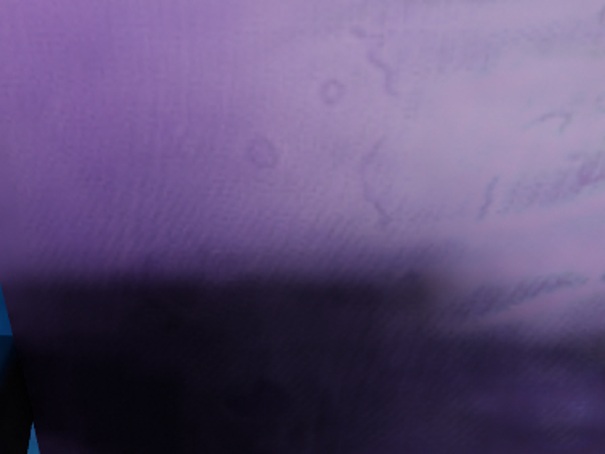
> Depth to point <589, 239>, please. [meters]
Depth: 0.115 m.
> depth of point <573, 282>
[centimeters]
Point <573, 282> sits about 11.9 cm away.
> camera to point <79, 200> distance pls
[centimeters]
Around 11.1 cm.
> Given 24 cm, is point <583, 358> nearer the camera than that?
yes
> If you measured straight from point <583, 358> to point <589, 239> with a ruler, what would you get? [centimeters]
My estimate is 1.8 cm.
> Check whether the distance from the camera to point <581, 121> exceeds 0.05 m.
yes
